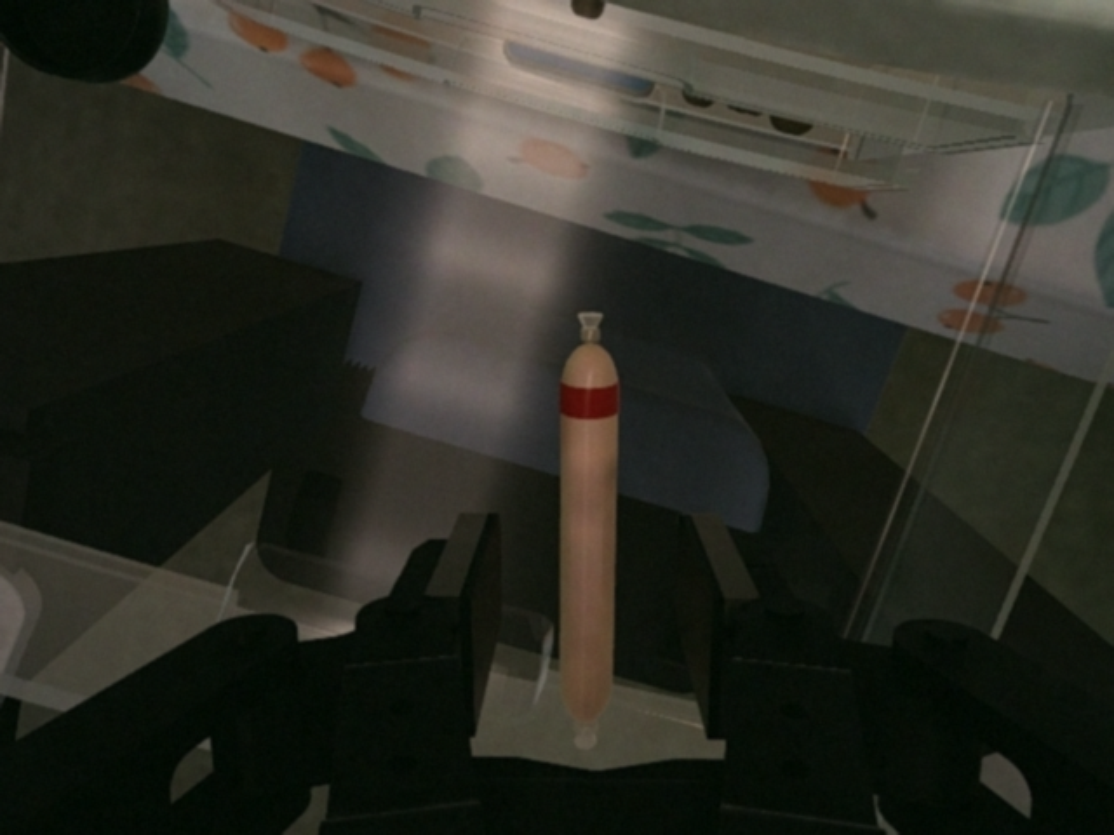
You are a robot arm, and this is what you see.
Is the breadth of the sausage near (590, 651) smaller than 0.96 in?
yes
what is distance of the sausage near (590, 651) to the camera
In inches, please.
approximately 6.9 in
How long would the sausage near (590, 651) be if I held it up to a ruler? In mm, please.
approximately 82 mm
